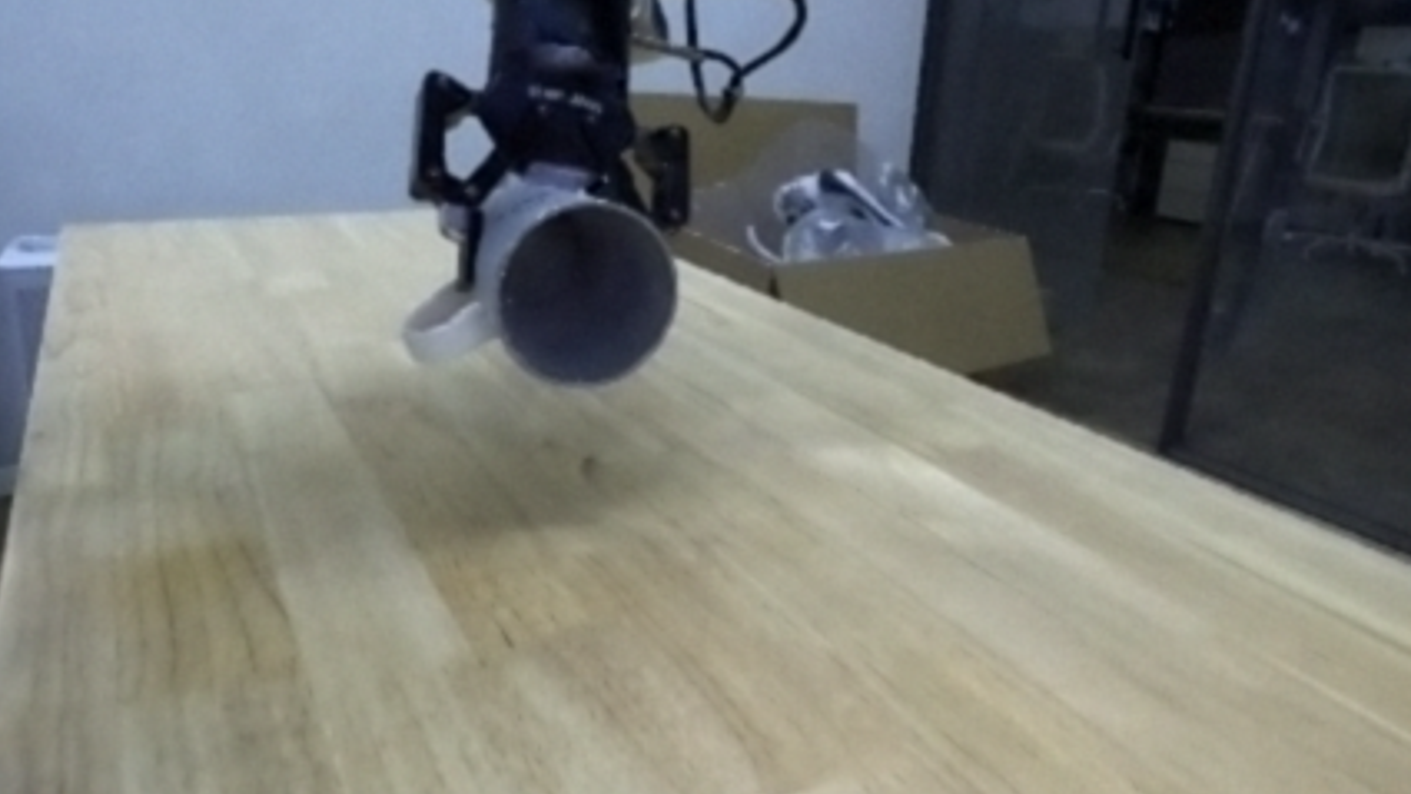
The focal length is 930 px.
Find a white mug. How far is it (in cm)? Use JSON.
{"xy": [549, 247], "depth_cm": 51.8}
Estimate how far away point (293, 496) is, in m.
0.41
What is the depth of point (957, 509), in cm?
42.9
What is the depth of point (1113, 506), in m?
0.44
